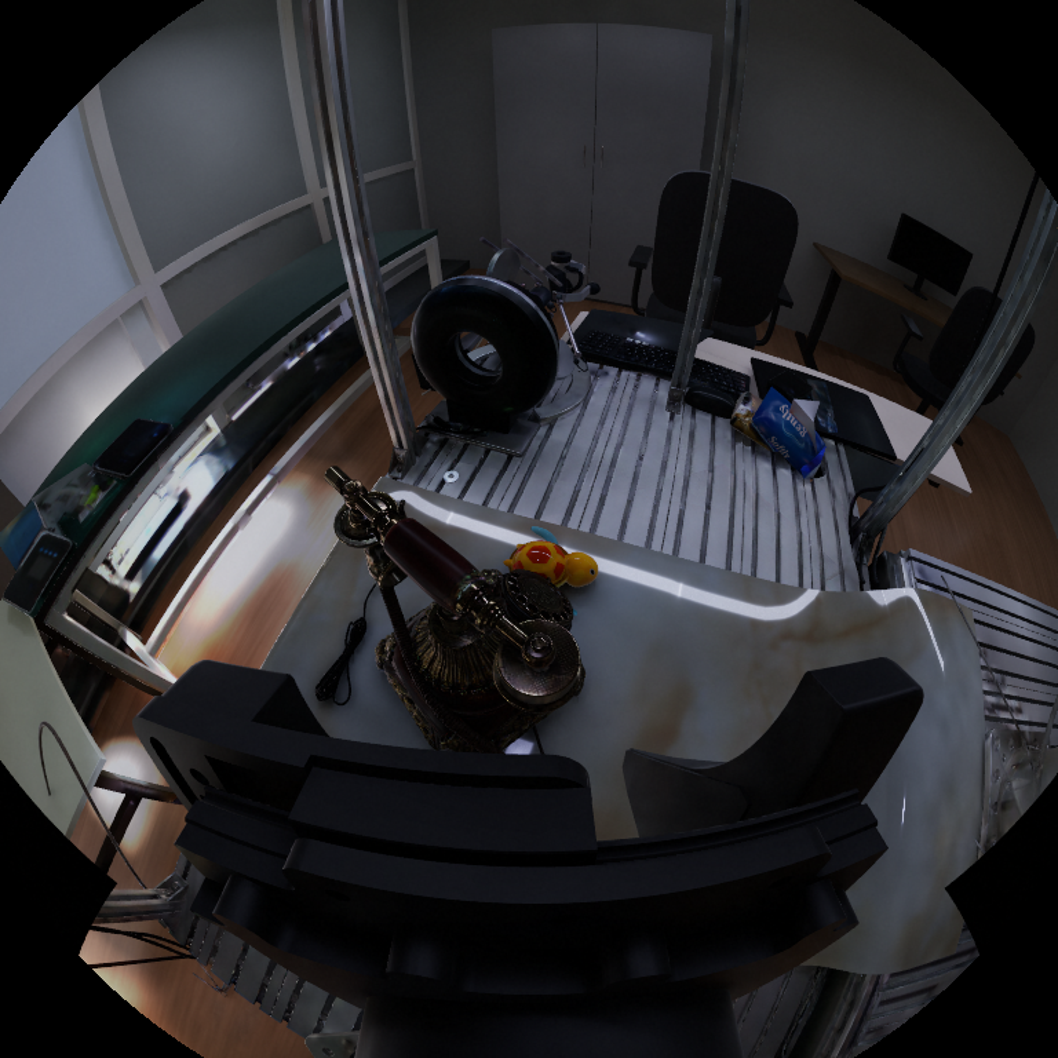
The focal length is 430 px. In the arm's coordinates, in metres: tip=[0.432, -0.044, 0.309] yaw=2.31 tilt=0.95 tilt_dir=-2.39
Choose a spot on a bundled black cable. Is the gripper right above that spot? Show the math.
Bundled black cable: at (336, 670)
Where the gripper would land: (537, 783)
Gap right in the picture: about -0.239 m
Gap up in the picture: about 0.114 m
Picture right, in the arm's axes = (cos(yaw), sin(yaw)) = (cos(2.31), sin(2.31)) = (-0.674, 0.739)
Picture up, in the arm's axes = (-sin(yaw), cos(yaw)) = (-0.739, -0.674)
Move = gap right * picture right + gap up * picture up = -0.239 * (-0.674, 0.739) + 0.114 * (-0.739, -0.674) = (0.077, -0.253) m
New position = tip + move = (0.432, -0.044) + (0.077, -0.253) = (0.509, -0.297) m
Length of the move = sqrt(0.077^2 + (-0.253)^2) = 0.264 m
Lined up (within 0.02 m)? 0.264 >= 0.02, so no
